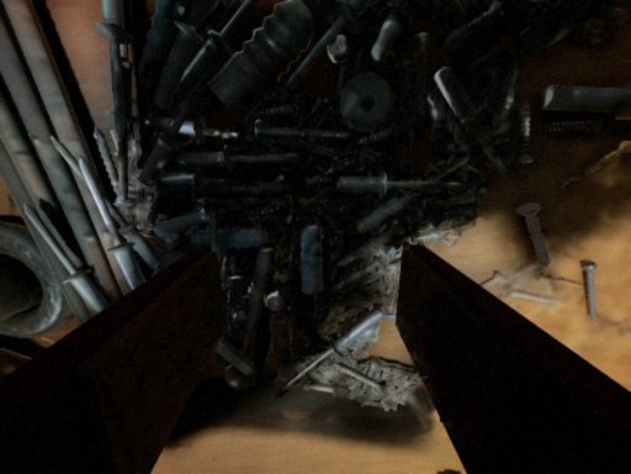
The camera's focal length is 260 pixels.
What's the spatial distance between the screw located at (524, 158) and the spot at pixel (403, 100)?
4.9 cm or so.
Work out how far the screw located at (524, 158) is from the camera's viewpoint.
I'd estimate 9.3 cm.
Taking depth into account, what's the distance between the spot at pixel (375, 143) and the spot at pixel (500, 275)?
The distance is about 7.3 cm.
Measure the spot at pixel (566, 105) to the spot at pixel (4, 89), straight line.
Somewhere around 18.1 cm.
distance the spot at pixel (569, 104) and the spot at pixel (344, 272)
Looks like 9.4 cm.
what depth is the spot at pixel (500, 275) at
The depth is 10.6 cm.
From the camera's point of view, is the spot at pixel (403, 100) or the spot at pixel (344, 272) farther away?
The spot at pixel (344, 272) is more distant.
